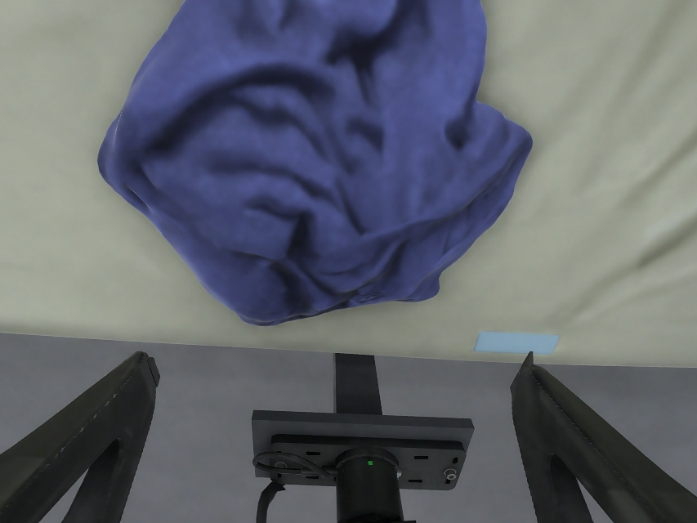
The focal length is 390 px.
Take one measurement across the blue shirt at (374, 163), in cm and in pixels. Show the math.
Physical size ≈ 26.6 cm
Opposite edges: (97, 163), (524, 163)
Apparent size = 524 − 97 = 427 px
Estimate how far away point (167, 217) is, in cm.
24.7
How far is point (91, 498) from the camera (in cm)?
8.5
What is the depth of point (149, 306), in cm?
34.2
